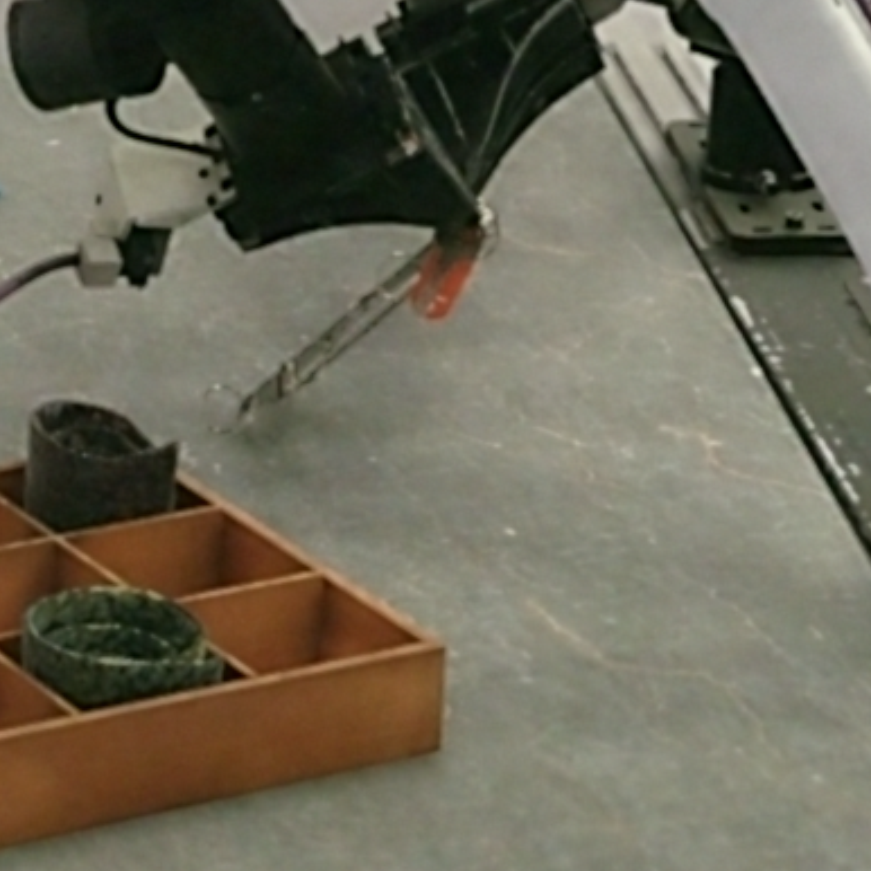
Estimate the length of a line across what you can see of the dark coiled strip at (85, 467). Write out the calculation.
Physical size ≈ 6.8 cm
Edges: (27, 465), (175, 471)
Apparent size = sqrt((175 - 27)^2 + (471 - 465)^2) = 148 px
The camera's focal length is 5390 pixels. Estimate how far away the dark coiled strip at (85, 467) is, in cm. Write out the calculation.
Depth = focal length * physical size / apparent size = 5390 * 6.8 / 148 = 247.6 cm
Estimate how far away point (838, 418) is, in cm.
263.8
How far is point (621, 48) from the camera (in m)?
3.23
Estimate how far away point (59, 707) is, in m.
2.15
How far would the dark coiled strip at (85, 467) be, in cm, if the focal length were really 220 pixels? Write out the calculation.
Depth = focal length * physical size / apparent size = 220 * 6.8 / 148 = 10.1 cm
